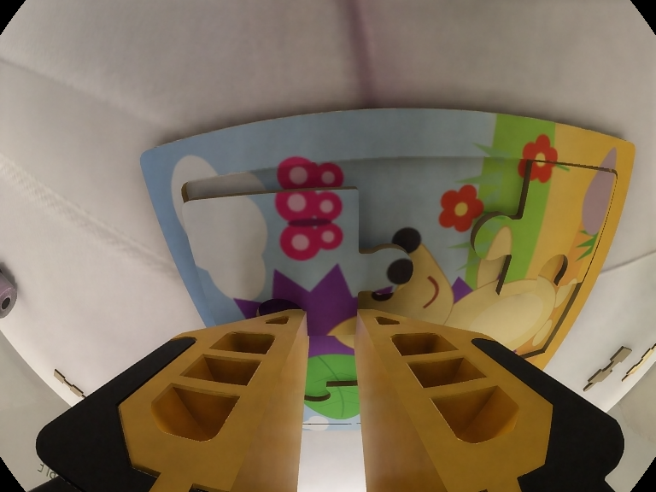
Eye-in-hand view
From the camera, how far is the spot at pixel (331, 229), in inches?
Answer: The spot at pixel (331, 229) sits about 2.4 in away.
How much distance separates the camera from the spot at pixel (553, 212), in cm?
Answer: Roughly 5.6 cm from the viewpoint.
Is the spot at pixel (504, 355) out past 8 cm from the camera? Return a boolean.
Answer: False
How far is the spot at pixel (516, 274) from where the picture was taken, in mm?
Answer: Estimated at 67 mm.
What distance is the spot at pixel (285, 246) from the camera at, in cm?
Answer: About 6.2 cm.
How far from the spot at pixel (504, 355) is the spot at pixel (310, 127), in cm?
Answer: About 5.7 cm apart.
